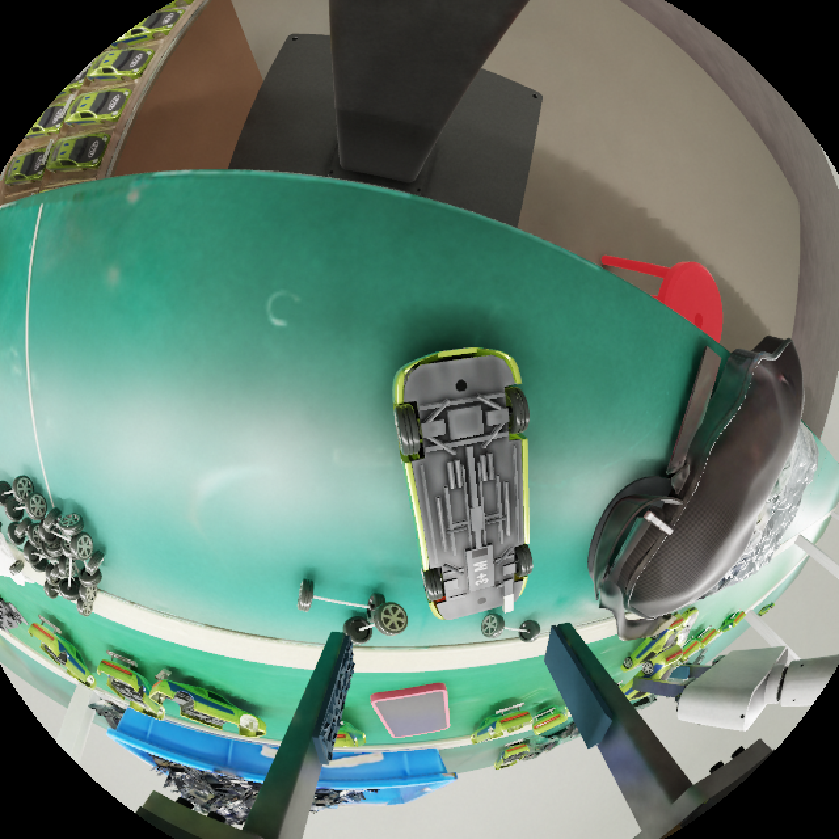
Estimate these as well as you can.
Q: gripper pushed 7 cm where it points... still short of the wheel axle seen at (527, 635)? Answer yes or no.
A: yes
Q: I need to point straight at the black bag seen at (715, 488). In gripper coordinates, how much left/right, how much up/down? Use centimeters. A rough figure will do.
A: right 22; up 4
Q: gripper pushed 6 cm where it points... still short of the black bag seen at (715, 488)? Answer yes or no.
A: yes
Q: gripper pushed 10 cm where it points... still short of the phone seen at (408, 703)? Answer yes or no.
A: yes
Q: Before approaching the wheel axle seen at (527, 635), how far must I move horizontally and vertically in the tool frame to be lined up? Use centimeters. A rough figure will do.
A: right 8; down 9
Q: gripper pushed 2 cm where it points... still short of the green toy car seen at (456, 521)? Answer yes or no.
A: yes
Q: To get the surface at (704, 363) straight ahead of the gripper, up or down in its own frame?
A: up
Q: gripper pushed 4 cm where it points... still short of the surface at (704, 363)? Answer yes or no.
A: yes
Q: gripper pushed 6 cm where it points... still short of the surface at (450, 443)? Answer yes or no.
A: no
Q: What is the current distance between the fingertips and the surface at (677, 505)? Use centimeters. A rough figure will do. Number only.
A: 21
